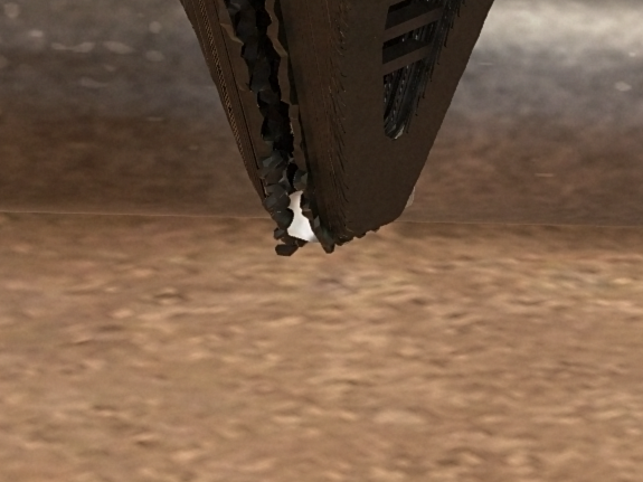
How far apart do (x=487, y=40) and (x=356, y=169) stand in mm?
181

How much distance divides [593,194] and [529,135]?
0.065 feet

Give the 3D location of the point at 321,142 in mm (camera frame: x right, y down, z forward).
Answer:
(0, -12, 412)

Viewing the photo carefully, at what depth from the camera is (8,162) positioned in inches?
22.98

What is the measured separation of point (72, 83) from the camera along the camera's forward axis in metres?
0.578

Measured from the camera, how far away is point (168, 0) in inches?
22.94

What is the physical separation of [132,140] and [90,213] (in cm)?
2.5

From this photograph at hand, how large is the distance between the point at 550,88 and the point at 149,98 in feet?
0.240

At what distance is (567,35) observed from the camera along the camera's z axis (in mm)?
597

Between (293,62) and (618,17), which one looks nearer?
(293,62)

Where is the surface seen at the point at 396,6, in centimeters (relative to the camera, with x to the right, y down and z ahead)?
(1.0, -3.0, 42.2)

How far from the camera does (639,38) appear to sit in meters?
0.600

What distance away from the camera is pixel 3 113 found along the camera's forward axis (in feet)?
1.895

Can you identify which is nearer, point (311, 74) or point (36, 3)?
point (311, 74)

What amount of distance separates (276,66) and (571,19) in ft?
0.620

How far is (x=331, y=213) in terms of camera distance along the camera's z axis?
0.420m

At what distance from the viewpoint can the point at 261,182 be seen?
1.392ft

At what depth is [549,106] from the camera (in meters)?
0.597

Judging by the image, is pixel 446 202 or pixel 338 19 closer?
pixel 338 19

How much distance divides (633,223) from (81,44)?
0.376ft

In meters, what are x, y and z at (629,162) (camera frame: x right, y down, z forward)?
(0.056, -0.014, 0.605)
